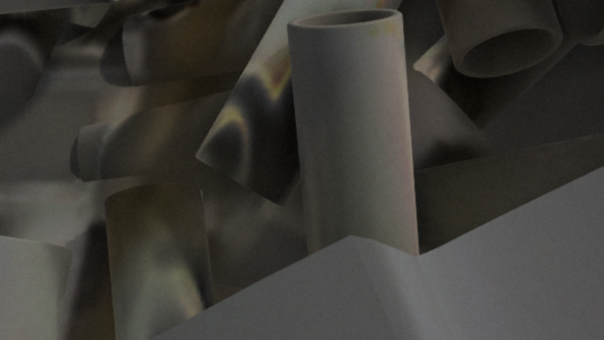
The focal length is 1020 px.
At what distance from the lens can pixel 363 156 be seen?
17.7cm

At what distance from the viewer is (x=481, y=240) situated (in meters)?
0.12

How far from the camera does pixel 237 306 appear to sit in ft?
0.32

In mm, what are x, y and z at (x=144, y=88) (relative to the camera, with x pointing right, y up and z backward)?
(-35, 18, -226)

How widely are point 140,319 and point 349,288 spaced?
0.11 meters

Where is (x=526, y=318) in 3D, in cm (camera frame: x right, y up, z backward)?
(2.5, -1.6, -11.7)

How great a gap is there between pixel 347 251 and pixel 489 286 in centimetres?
2.9

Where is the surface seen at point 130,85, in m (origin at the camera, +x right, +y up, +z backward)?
(-0.039, 0.019, -0.227)

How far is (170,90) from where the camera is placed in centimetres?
22.5

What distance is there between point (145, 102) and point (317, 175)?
0.06 m

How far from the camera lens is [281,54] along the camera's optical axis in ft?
0.63

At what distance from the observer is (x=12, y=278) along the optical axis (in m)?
0.19

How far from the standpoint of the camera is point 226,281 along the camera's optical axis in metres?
0.21

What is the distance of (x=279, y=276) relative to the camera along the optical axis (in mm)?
98

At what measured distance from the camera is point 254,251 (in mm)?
211
